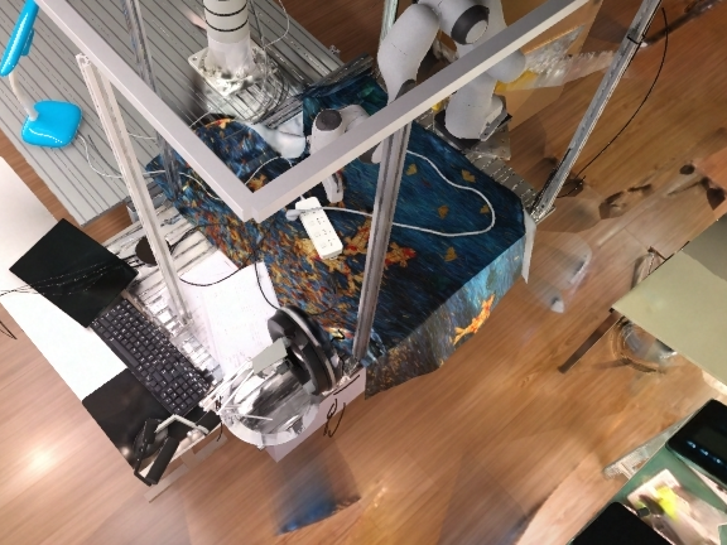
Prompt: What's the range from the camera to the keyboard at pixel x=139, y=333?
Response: approximately 6.5 ft

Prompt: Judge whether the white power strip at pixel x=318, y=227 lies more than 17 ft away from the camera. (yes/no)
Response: no

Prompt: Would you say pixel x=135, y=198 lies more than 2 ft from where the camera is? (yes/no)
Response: yes

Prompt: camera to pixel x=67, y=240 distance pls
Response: approximately 6.9 ft

